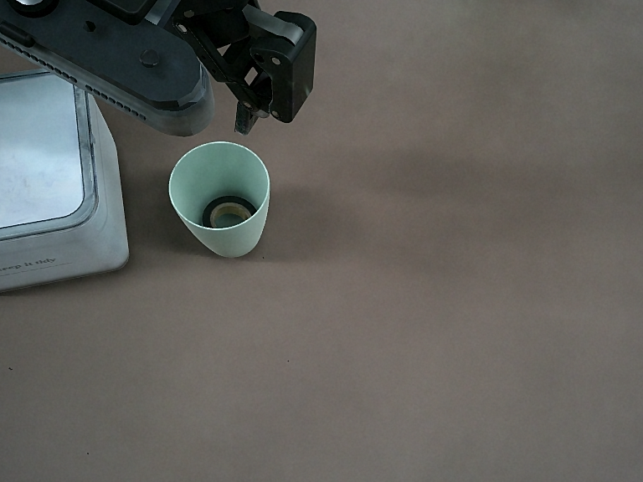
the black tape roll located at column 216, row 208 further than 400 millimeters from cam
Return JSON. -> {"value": true}
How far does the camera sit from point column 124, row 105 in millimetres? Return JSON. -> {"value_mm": 227}
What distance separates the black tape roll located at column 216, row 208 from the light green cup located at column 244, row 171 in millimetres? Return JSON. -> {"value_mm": 49}
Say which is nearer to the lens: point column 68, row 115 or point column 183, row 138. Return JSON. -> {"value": "point column 68, row 115"}
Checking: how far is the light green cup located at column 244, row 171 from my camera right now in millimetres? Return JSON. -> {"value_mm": 555}
